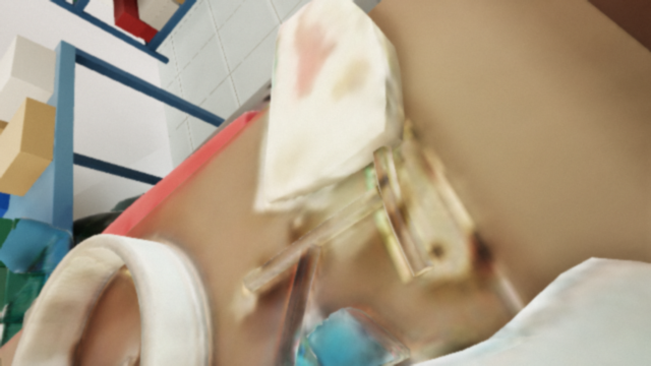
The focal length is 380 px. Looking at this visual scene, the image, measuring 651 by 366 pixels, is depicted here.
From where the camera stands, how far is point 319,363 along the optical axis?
7.5 cm

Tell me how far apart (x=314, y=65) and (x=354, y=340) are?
72 mm

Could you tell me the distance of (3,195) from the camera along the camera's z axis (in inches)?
37.04

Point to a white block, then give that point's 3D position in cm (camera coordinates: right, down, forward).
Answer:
(327, 134), at (0.0, -1.2, 9.5)

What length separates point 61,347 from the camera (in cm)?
15.1

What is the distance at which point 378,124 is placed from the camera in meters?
0.084

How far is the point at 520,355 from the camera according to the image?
3.6cm

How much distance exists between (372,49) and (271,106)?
42 millimetres

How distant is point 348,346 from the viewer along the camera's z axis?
7.3 centimetres

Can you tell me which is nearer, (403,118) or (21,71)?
(403,118)

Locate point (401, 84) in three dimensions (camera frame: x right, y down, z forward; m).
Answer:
(0.019, -0.025, 0.094)

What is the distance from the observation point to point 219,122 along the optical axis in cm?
145.9

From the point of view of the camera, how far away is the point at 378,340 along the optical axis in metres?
0.073

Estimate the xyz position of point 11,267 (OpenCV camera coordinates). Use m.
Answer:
(-0.533, 0.144, 0.639)

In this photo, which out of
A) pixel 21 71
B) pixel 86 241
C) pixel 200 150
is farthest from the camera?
pixel 21 71

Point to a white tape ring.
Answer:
(151, 269)

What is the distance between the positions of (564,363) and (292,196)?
0.079 m
